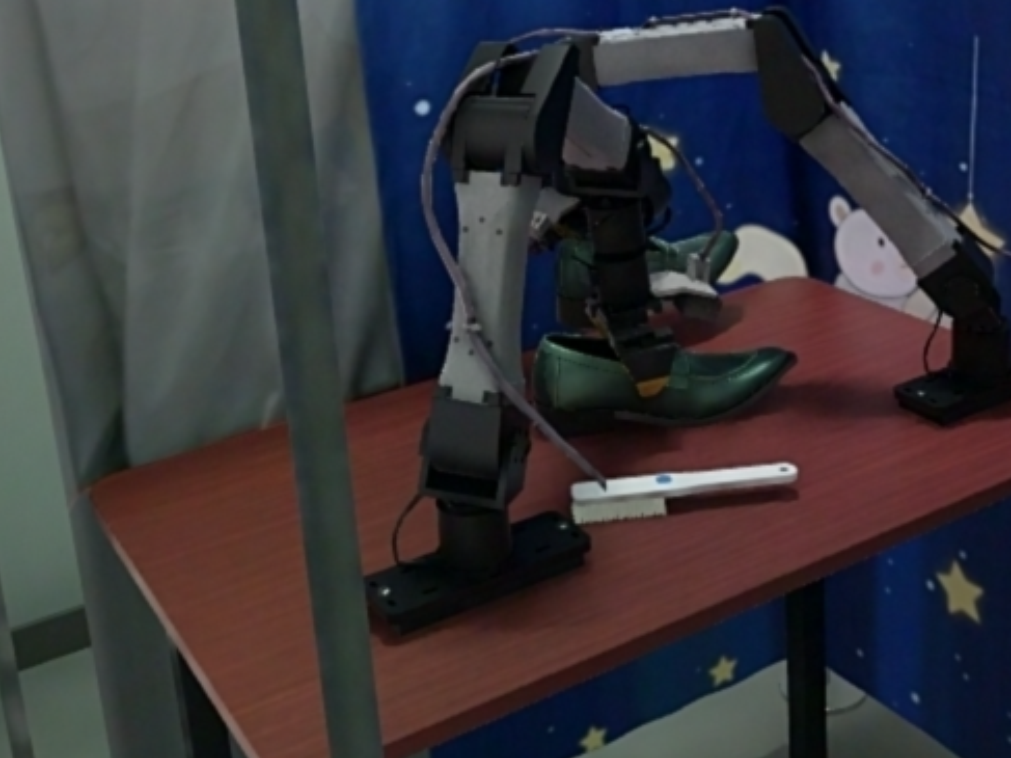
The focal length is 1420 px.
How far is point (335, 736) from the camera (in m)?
0.58
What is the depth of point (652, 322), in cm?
179.5
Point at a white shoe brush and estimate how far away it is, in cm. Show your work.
Location: (619, 501)
Edge pixels: (573, 504), (792, 480)
Size in pixels = √((792 − 573)² + (504 − 480)²) = 220 px
Actual size ≈ 20.9 cm
Distance = focal length × actual size ÷ size in pixels = 1420 × 20.9 ÷ 220 = 134.9 cm
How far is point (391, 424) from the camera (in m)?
1.56
